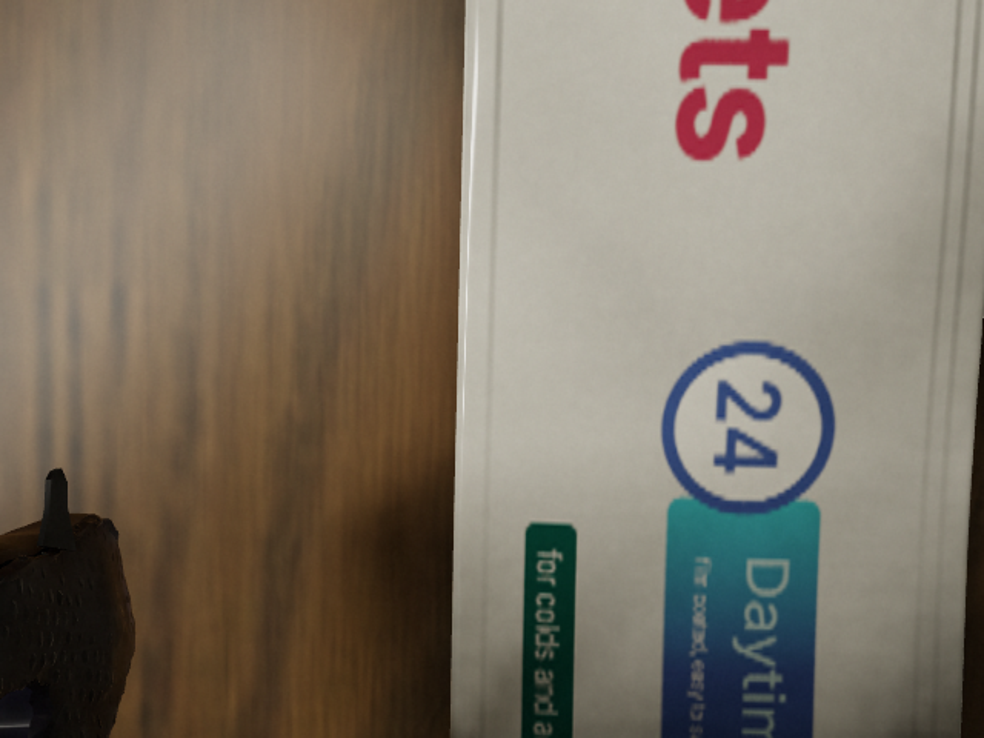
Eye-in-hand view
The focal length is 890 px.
Using the camera on my hand, how far up or down is the spot at <872, 142> from where I point?
A: 33 millimetres up
B: 33 millimetres down
Answer: A
camera to the spot at <903, 42> distance pls
A: 116 millimetres
B: 169 millimetres
C: 79 millimetres
Answer: C
How far forward until the jaws are level with the spot at <840, 183>, in mm?
Answer: 17 millimetres
What distance separates the spot at <872, 142> from the camera?
A: 127 millimetres
B: 80 millimetres
Answer: B
Teleop check: in the wrist view, should I jog up or down to line up with the spot at <840, 183>, and how far?
A: 30 millimetres down
B: 30 millimetres up
Answer: B
Relative to the hand, does the spot at <840, 183> fall on the left or right?
A: right
B: left
Answer: A
Tell me whether the spot at <903, 42> is left or right of the end effector.
A: left
B: right
Answer: B
I need to center on the spot at <872, 142>. Shift left or right?
A: left
B: right
Answer: B
